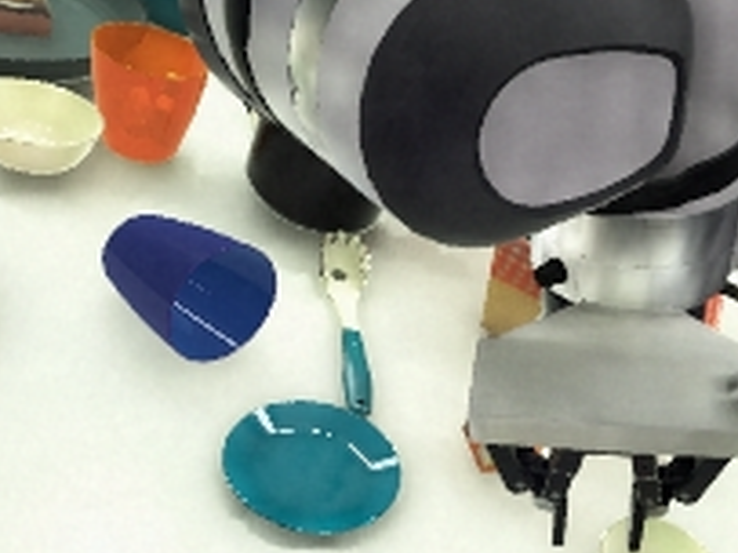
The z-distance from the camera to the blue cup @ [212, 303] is 24.2 inches.
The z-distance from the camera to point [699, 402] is 11.5 inches.
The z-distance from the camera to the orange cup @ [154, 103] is 27.3 inches.
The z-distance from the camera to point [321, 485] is 20.4 inches.
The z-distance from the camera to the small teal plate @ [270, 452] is 20.9 inches.
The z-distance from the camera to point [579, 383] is 12.0 inches.
